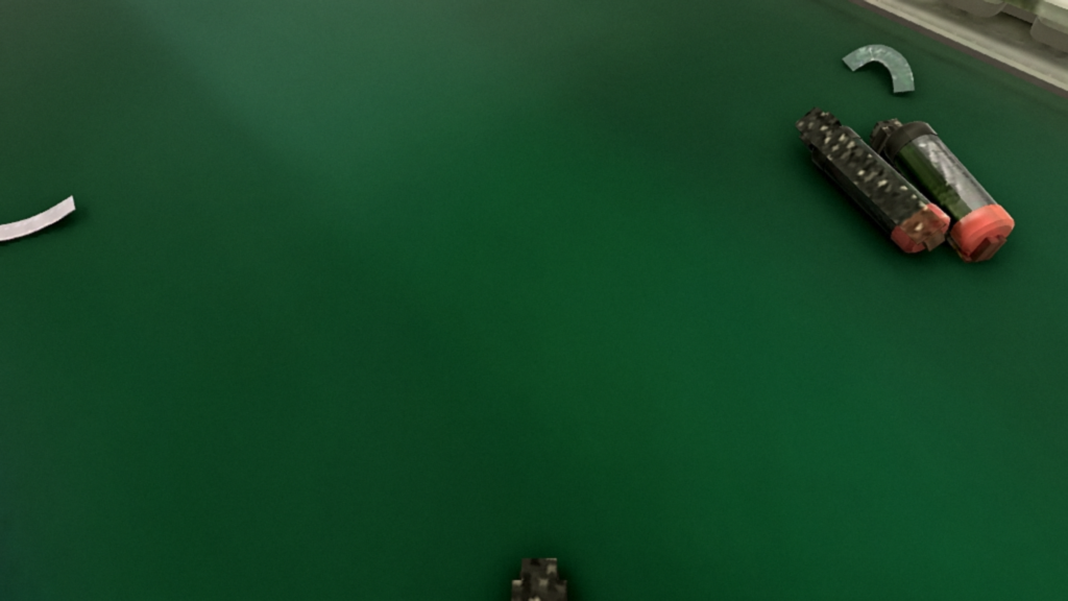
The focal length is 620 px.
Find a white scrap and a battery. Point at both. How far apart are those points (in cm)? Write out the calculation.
White scrap: pixel (42, 217), depth: about 23.5 cm
Battery: pixel (829, 146), depth: about 23.4 cm
Gap across the image: about 29.9 cm
Depth gap = 23.5 - 23.4 = 0.1 cm
Distance = sqrt(gap across the image^2 + depth gap^2) = sqrt(29.9^2 + 0.1^2) = 29.9 cm
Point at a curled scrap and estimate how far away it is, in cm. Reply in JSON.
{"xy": [897, 63], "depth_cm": 27.5}
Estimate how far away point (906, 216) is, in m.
0.213
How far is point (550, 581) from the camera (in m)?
0.154
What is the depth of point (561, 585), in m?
0.153
